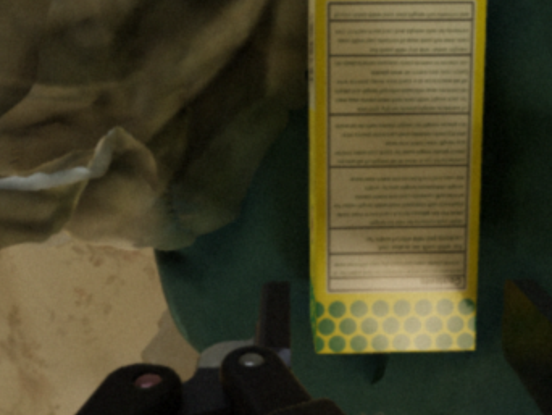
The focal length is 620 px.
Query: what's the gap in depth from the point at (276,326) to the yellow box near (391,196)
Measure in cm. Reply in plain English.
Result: Roughly 3.1 centimetres farther from the camera.
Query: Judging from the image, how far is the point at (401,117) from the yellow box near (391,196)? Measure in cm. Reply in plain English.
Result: Somewhere around 2.1 centimetres.
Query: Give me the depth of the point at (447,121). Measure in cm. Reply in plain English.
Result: Roughly 16.4 centimetres.
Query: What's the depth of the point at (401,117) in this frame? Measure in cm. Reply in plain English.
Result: It's roughly 16.3 centimetres from the lens.
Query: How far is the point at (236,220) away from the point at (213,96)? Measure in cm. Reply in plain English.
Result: Roughly 4.8 centimetres.
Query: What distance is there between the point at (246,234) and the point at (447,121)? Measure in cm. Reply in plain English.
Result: About 9.1 centimetres.
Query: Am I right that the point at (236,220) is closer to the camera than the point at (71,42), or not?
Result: No.
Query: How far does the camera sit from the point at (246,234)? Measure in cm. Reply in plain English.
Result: 22.7 centimetres.
